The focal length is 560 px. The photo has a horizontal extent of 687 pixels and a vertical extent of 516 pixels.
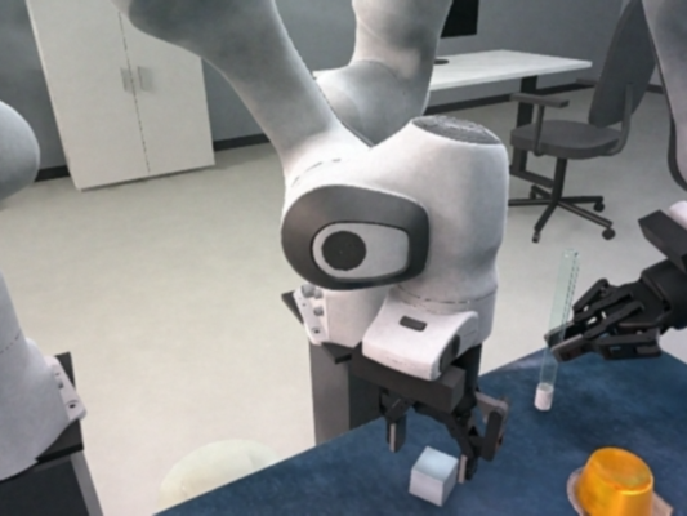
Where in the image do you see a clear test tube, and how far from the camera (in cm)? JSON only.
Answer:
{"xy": [561, 305], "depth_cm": 61.9}

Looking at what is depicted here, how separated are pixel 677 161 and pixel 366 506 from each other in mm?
526

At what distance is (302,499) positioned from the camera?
1.938 ft

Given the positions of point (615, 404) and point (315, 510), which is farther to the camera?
point (615, 404)

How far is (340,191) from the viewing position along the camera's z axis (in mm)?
403

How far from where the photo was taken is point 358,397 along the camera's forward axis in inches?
32.67

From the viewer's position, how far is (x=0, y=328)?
1.937 ft

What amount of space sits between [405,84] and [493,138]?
31.4 cm

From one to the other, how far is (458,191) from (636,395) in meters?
0.485

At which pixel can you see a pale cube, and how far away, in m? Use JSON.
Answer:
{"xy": [431, 470], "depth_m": 0.577}

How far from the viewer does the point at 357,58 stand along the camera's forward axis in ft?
2.339

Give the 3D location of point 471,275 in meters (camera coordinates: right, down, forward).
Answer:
(0.099, 0.013, 0.438)

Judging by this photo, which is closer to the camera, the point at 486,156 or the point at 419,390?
the point at 486,156

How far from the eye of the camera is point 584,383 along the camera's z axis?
0.743 metres

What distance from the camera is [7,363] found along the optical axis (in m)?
0.603

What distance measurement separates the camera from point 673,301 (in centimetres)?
59.0

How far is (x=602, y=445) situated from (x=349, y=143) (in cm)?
45.6

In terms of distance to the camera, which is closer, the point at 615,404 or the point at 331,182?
the point at 331,182

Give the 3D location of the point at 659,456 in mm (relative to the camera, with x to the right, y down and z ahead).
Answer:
(354, 221, 632)
